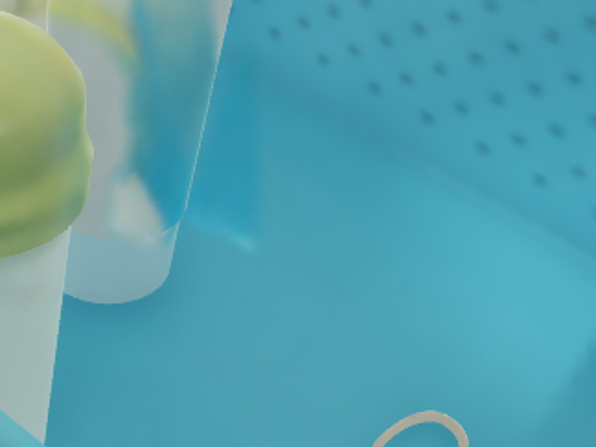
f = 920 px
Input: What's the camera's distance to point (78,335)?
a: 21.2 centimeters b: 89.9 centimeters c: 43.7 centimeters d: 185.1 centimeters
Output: a
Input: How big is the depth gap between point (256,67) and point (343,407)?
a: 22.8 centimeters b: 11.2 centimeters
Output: b
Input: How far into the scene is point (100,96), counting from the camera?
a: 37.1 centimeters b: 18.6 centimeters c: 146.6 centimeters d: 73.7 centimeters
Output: b
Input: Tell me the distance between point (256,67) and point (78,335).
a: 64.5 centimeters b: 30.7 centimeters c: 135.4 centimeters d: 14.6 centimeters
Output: d
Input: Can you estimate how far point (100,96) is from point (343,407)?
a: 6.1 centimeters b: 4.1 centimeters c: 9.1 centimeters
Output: c
